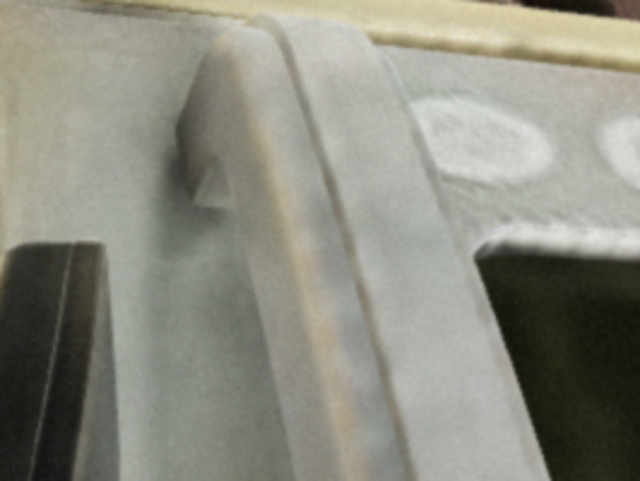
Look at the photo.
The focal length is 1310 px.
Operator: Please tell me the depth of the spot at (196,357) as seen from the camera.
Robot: Maybe 147 mm.
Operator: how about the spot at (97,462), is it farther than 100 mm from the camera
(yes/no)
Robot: no
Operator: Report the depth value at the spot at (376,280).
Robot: Approximately 119 mm.
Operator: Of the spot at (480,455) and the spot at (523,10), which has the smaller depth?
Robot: Going with the spot at (480,455).
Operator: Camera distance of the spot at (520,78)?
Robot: I'd say 200 mm.
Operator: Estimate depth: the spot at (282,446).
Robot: Around 144 mm.
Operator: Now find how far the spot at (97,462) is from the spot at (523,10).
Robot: Roughly 145 mm in a straight line.
